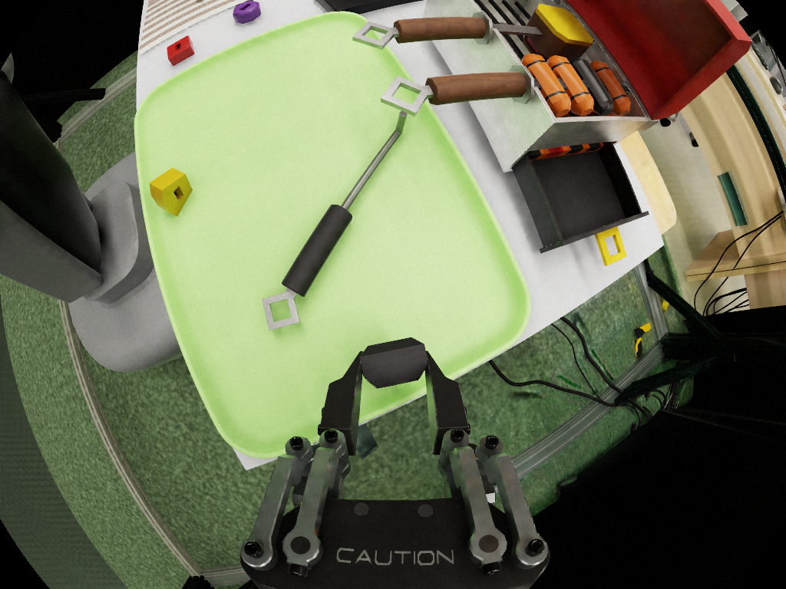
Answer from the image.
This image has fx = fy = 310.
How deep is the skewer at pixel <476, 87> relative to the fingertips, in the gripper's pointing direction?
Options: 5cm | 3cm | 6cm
6cm
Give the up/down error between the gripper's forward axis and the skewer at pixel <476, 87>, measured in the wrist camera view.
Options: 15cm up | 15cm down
15cm up
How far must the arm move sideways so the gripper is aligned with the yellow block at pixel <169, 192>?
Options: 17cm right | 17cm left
17cm left
